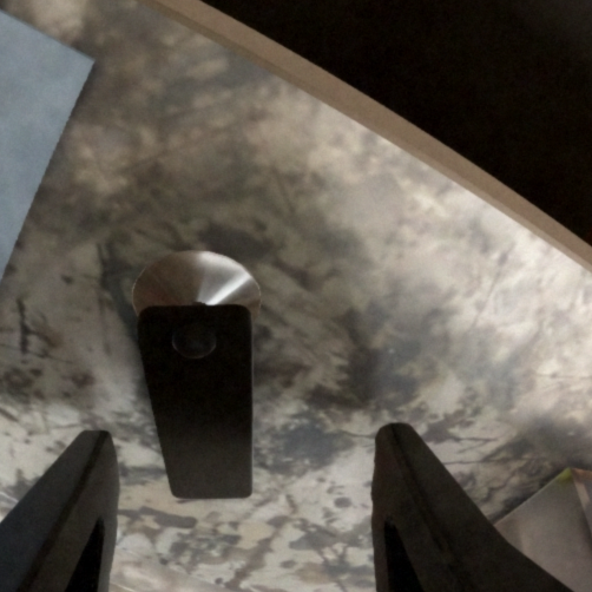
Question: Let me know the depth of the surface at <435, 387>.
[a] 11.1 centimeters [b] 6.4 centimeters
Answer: a

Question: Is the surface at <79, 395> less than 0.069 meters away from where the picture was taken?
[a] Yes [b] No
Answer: b

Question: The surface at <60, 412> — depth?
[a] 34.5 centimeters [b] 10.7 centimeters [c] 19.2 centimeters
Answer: b

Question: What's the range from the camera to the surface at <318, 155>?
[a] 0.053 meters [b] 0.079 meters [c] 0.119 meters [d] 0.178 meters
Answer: b

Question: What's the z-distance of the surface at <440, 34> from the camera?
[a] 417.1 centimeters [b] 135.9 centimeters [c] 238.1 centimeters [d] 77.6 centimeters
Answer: d

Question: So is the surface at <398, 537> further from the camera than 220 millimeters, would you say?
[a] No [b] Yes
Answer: a

